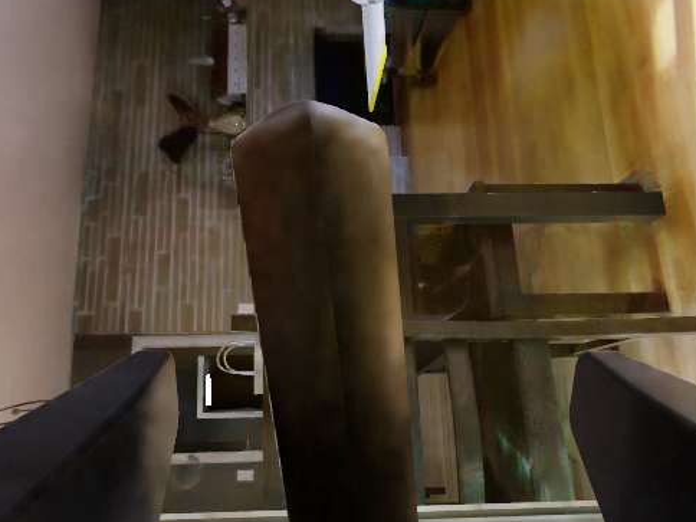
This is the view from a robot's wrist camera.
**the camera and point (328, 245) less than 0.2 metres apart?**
yes

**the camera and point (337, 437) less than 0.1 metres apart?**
yes

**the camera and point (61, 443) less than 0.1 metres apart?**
yes

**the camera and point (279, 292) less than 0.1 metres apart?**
yes

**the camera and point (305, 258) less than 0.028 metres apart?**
no

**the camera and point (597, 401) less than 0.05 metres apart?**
no

